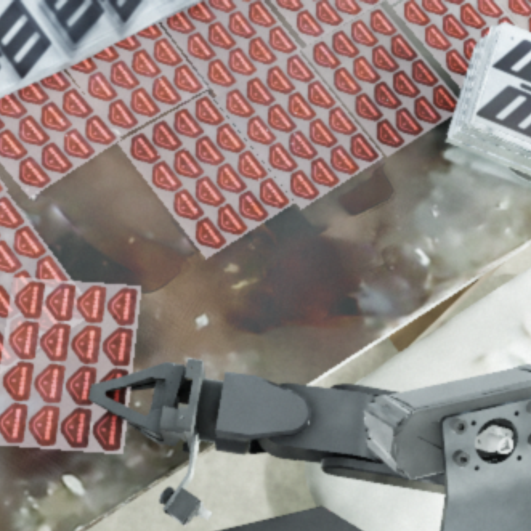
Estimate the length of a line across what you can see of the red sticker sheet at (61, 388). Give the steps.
Physical span ≈ 16.2 cm
Opposite edges: (55, 449), (74, 280)
Span in the image = √((74 - 55)² + (449 - 280)²) = 170 px
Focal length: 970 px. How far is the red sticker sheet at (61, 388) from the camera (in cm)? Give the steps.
Distance = focal length × physical span / span in the image = 970 × 16.2 / 170 = 92.4 cm
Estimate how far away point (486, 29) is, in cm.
117.6
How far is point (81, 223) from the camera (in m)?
1.024
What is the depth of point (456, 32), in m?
1.168
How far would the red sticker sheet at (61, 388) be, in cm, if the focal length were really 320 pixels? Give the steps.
Distance = focal length × physical span / span in the image = 320 × 16.2 / 170 = 30.5 cm
